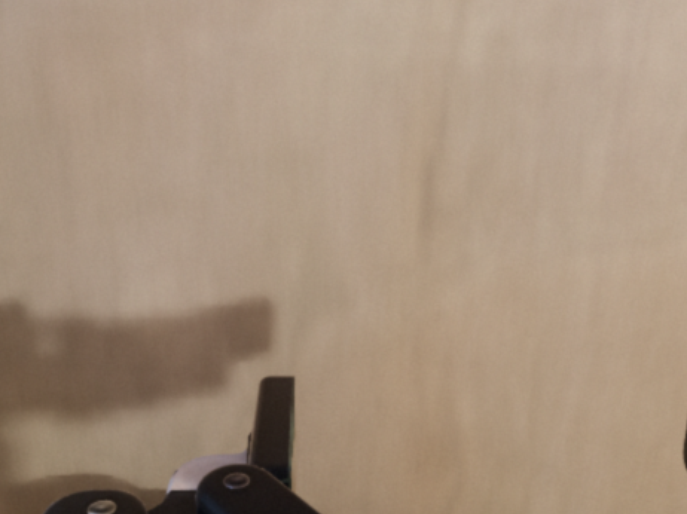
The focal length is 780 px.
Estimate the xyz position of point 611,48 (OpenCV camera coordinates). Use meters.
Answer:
(0.083, -0.065, 0.247)

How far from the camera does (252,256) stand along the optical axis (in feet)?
0.881

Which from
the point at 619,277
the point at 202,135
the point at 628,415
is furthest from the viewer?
the point at 628,415

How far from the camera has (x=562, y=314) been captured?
0.282 meters

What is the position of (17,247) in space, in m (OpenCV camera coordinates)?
(-0.113, -0.003, 0.264)

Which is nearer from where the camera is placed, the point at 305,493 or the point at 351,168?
the point at 351,168

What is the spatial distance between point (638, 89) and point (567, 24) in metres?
0.032

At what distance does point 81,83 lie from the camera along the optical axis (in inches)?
9.61

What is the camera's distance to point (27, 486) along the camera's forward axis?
30.2 centimetres

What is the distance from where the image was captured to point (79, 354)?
280mm

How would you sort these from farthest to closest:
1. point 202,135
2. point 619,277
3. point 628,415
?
point 628,415 > point 619,277 > point 202,135

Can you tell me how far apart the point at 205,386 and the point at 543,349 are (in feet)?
0.411

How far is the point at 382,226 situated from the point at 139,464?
0.135 m

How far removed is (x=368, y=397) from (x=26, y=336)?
12.8 centimetres

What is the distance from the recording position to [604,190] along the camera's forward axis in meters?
0.265

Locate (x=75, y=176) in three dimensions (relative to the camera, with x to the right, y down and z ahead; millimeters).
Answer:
(-89, -27, 255)

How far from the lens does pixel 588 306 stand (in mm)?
281

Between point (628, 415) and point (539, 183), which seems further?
point (628, 415)

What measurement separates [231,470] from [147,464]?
0.203 metres

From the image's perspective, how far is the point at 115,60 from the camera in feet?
0.793

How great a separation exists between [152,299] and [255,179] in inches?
2.29

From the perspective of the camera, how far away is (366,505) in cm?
31.1
